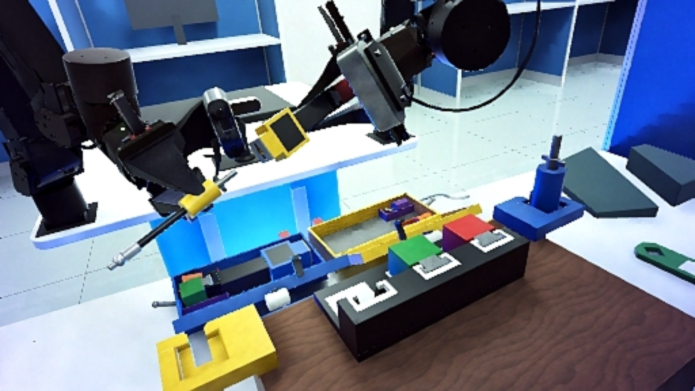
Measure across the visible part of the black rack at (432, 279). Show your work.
Real span ≈ 12.8 cm
Edges: (334, 328), (521, 235)
Apparent span = √((521 − 334)² + (328 − 235)²) = 209 px
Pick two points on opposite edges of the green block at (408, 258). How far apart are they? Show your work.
Real span ≈ 3.4 cm
Edges: (388, 267), (438, 247)
Apparent span = √((438 − 388)² + (267 − 247)²) = 54 px
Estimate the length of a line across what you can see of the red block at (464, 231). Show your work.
Real span ≈ 3.4 cm
Edges: (442, 235), (495, 227)
Apparent span = √((495 − 442)² + (235 − 227)²) = 54 px
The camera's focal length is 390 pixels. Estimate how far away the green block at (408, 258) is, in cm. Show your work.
Distance = focal length × real span / apparent span = 390 × 3.4 / 54 = 24.6 cm
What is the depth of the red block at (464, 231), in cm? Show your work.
Distance = focal length × real span / apparent span = 390 × 3.4 / 54 = 24.6 cm
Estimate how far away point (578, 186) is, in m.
0.568
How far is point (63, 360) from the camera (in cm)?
37.6
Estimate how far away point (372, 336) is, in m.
0.201
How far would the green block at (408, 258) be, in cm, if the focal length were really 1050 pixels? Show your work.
Distance = focal length × real span / apparent span = 1050 × 3.4 / 54 = 66.1 cm
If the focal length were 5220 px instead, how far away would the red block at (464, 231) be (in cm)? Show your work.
Distance = focal length × real span / apparent span = 5220 × 3.4 / 54 = 328.7 cm
